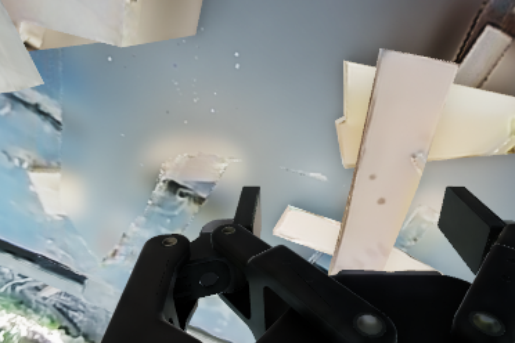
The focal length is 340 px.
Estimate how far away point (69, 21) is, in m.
0.15
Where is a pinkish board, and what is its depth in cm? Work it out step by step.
Pixel: (388, 176)
Edges: (356, 160), (421, 175)
Span in pixels = √((421 - 356)² + (175 - 160)²) = 67 px
True span ≈ 6.9 cm
Depth = focal length · true span / span in pixels = 340 · 6.9 / 67 = 35.0 cm
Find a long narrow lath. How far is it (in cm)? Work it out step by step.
Pixel: (319, 234)
Edges: (279, 219), (337, 239)
Span in pixels = √((337 - 279)² + (239 - 219)²) = 61 px
True span ≈ 7.1 cm
Depth = focal length · true span / span in pixels = 340 · 7.1 / 61 = 39.6 cm
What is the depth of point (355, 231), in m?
0.37
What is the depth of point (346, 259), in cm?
38.7
